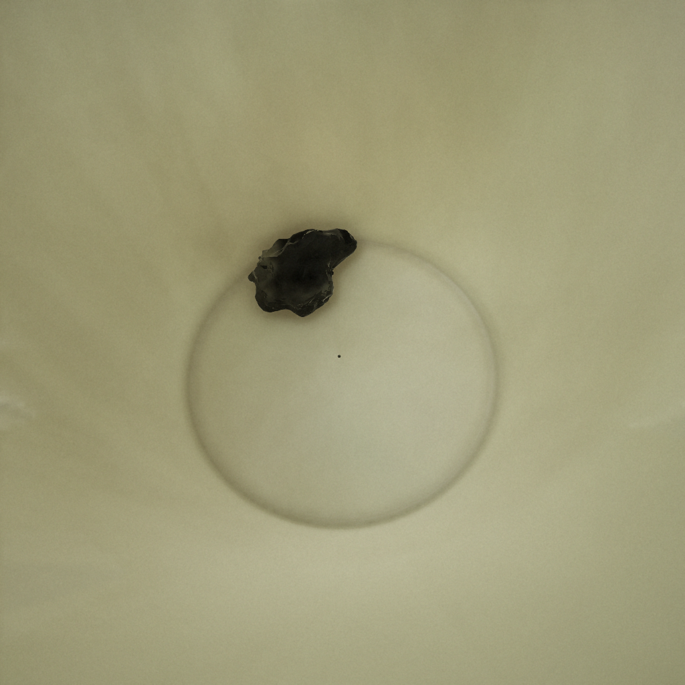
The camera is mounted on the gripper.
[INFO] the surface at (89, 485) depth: 6.8 cm.
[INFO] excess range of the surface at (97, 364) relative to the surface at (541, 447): 2.3 cm.
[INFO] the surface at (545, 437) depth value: 10.9 cm.
